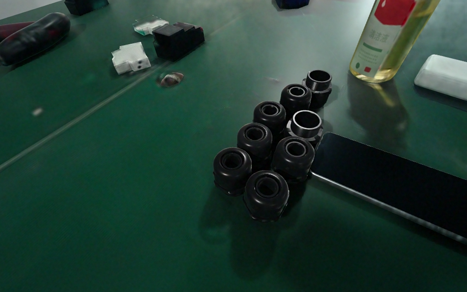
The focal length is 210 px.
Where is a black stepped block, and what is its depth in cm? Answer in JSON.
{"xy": [170, 40], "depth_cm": 39.1}
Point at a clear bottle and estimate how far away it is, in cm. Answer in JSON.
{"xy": [384, 58], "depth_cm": 31.2}
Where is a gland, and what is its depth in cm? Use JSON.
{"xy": [301, 120], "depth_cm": 25.4}
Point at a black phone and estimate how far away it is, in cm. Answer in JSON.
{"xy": [444, 191], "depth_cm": 21.4}
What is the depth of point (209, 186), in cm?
24.1
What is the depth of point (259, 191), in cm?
18.4
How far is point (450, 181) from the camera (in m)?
0.22
